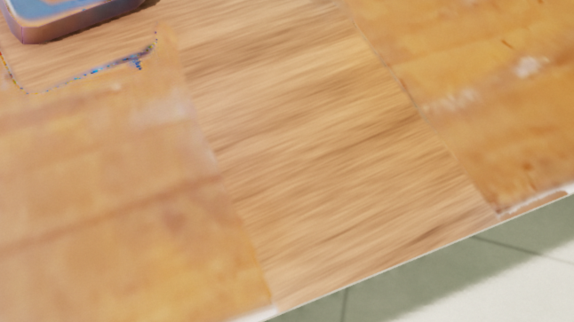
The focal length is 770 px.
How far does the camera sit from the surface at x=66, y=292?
~16.9 inches.

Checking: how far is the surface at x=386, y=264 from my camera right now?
~19.2 inches.

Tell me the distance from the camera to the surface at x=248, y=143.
~19.5 inches.

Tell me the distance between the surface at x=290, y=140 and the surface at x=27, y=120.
~6.4 inches.

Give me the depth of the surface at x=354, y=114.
~20.6 inches.

